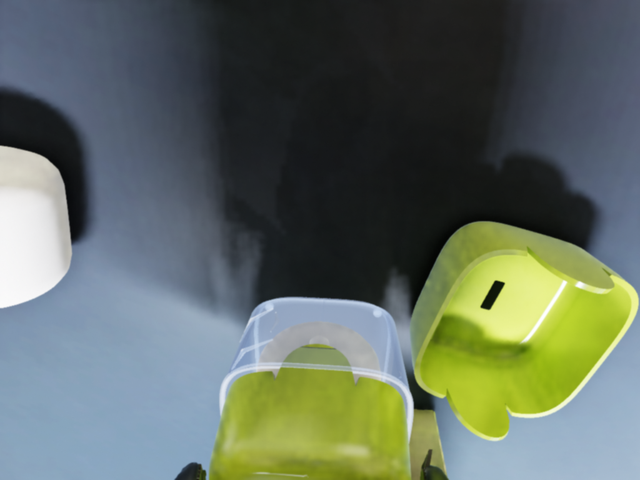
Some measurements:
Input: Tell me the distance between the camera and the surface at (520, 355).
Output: About 12.0 cm
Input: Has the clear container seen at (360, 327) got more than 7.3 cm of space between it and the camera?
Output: Yes
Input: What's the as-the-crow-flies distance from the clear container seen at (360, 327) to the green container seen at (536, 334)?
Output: About 5.4 cm
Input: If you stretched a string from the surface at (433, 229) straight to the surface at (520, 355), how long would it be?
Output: About 4.8 cm
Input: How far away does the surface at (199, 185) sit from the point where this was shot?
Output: About 10.7 cm
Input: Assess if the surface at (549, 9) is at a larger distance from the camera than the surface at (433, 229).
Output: No
